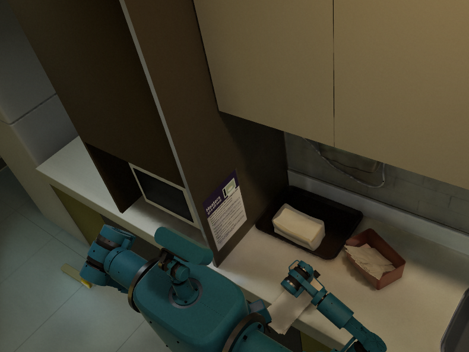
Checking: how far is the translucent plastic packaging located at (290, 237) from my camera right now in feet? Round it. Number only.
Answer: 6
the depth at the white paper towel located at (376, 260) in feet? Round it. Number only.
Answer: 6
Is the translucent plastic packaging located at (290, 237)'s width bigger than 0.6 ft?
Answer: no
